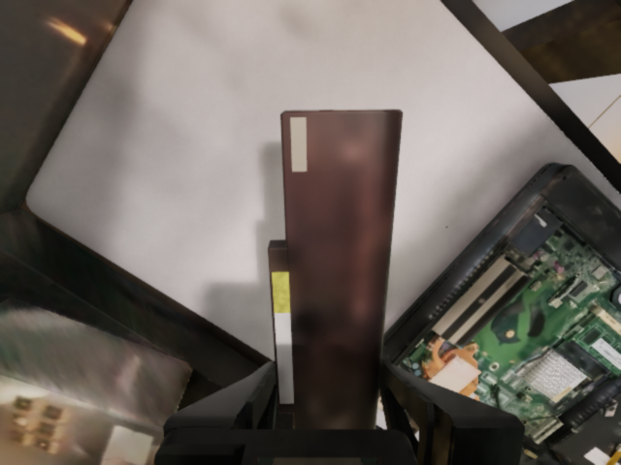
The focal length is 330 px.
Seen from the camera, the dark long bar at x=359, y=169 lies at a depth of 123 mm.
Judging by eye, the surface at x=354, y=317 is 147 mm from the camera.
Measured from the camera, the surface at x=614, y=236 is 246 mm away.
Of the surface at x=379, y=461 and the surface at x=443, y=238, the more distant from the viewpoint is the surface at x=443, y=238.
A string stretched from the dark long bar at x=359, y=169 to the surface at x=443, y=238 would measure 171 mm.
The scene depth at the surface at x=315, y=253 is 135 mm.
